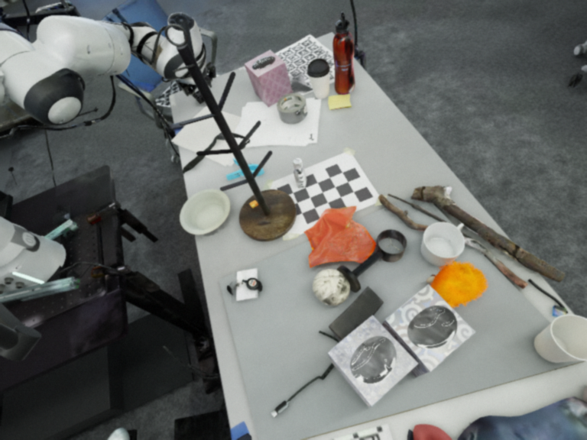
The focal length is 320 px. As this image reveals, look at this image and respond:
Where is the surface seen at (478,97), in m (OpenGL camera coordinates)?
(1.158, 0.769, -2.024)

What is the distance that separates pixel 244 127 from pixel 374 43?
1893 mm

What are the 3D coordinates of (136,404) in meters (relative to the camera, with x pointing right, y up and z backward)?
(-0.667, -0.784, -1.371)

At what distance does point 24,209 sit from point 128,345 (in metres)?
0.78

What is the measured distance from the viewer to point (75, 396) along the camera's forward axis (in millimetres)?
1343

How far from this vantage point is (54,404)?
1.34 metres

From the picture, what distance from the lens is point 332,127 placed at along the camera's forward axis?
1087 mm

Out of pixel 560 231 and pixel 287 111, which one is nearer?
pixel 287 111

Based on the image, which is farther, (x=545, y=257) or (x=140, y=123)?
(x=140, y=123)

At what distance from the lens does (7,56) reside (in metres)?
0.59

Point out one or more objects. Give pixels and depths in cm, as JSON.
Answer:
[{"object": "white mug", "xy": [435, 239], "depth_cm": 79.7}, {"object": "white ball", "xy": [329, 290], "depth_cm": 72.0}, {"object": "thin wood branch", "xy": [494, 258], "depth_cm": 73.9}, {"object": "orange red plastic bag", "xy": [338, 244], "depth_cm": 81.9}, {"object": "grey tissue box", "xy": [377, 362], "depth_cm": 57.1}, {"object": "stand", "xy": [278, 211], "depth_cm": 92.9}]

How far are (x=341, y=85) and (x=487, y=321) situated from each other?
855 mm

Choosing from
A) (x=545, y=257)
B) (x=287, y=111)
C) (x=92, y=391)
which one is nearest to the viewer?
(x=287, y=111)

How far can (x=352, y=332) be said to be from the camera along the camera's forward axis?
1.983ft

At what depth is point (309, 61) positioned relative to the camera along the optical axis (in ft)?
4.27

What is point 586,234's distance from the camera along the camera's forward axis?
146.5cm

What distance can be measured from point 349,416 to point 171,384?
1024 mm

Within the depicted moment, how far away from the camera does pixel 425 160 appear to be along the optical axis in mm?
942
